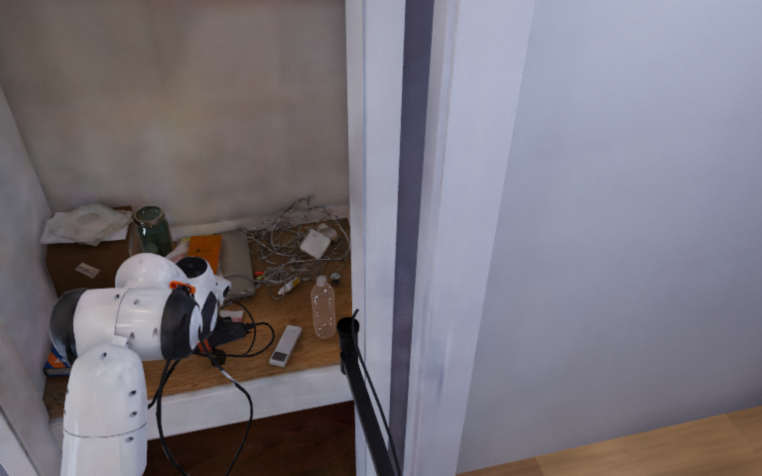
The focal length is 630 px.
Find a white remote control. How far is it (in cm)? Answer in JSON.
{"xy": [276, 357], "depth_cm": 164.9}
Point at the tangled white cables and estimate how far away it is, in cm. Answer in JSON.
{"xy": [279, 246], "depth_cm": 199.8}
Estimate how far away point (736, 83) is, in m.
1.41
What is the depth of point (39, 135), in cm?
171.9
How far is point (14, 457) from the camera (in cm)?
137.7
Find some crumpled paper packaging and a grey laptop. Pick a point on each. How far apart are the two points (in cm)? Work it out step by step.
Crumpled paper packaging: pixel (66, 219), depth ≈ 179.0 cm
Grey laptop: pixel (241, 264), depth ≈ 192.4 cm
Offset across the image ≈ 48.3 cm
Depth offset = 192.4 - 179.0 = 13.4 cm
Distance = √(offset across the image² + depth offset²) = √(48.3² + 13.4²) = 50.1 cm
